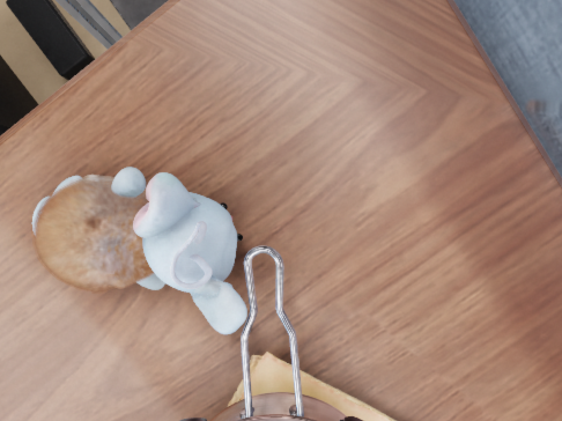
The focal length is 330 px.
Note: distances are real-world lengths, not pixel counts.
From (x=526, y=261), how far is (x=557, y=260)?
1.5 cm

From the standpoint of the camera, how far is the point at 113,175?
153 millimetres

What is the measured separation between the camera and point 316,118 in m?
0.150

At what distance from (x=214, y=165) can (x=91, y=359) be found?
0.107 meters

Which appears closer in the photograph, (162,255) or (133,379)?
(162,255)

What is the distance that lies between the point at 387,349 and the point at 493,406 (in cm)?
6.0

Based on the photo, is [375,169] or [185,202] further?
[375,169]

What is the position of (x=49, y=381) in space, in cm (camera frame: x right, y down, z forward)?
(-10.9, 8.2, 15.2)

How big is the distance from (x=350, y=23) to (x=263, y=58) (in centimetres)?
4.0

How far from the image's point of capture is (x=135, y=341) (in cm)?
15.0

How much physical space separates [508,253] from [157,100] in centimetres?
17.1

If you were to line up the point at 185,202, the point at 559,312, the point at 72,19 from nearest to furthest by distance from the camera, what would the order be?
the point at 185,202
the point at 559,312
the point at 72,19

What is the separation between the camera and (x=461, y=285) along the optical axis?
0.473 feet

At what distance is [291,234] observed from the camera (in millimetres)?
149

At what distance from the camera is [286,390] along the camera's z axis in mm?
141

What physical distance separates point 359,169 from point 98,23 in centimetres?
35.4

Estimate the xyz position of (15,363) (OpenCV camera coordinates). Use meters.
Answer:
(-0.124, 0.073, 0.153)

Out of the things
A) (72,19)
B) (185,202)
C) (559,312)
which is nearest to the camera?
(185,202)

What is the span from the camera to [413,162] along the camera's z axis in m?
0.147

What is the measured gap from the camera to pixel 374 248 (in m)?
0.147

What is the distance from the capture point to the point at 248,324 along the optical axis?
117mm

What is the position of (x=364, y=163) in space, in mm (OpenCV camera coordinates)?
(38, -19, 148)

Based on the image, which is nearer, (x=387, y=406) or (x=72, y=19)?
(x=387, y=406)
